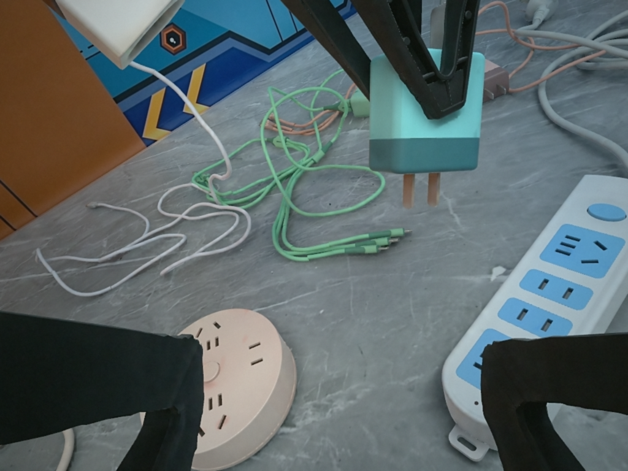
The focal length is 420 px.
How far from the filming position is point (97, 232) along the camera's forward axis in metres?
0.525

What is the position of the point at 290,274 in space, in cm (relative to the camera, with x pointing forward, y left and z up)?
(35.5, 2.0, -3.3)

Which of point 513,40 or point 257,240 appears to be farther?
point 513,40

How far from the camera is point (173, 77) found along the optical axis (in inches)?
27.95

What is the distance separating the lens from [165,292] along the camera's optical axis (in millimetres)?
393

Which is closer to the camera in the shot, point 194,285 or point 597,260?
point 597,260

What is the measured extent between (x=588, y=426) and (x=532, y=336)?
4.9 cm

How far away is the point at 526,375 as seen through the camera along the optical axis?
69mm

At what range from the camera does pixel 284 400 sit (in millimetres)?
257

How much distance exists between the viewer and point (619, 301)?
23.2 cm

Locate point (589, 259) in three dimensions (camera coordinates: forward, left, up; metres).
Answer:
(0.237, -0.155, -0.013)

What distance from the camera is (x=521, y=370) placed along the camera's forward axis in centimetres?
7.0

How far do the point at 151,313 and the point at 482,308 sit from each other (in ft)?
0.912

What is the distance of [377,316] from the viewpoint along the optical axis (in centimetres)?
29.5

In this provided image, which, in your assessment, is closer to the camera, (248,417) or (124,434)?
(248,417)

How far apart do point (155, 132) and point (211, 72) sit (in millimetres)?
146

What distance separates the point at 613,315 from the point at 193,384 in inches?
9.53
